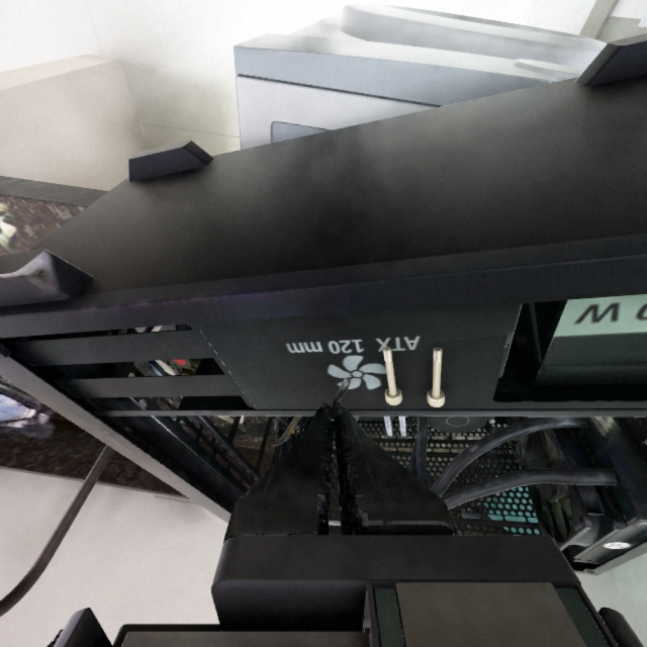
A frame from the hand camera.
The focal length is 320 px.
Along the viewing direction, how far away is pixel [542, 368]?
Approximately 15.5 cm

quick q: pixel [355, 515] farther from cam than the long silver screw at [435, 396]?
No

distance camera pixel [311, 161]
Approximately 20.3 cm

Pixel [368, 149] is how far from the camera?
Approximately 19.6 cm

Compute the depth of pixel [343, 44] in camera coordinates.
Approximately 32.5 cm

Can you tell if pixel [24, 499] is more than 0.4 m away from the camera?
Yes

